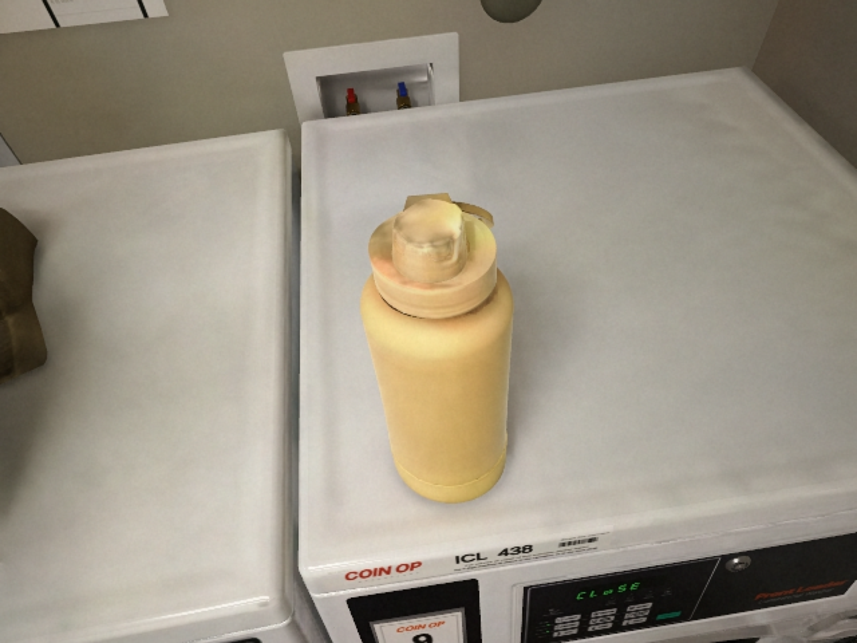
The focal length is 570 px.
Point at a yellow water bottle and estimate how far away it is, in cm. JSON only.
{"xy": [454, 418], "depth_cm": 35.8}
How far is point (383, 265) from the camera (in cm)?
29.6
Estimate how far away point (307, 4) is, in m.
0.834
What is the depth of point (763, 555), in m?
0.495
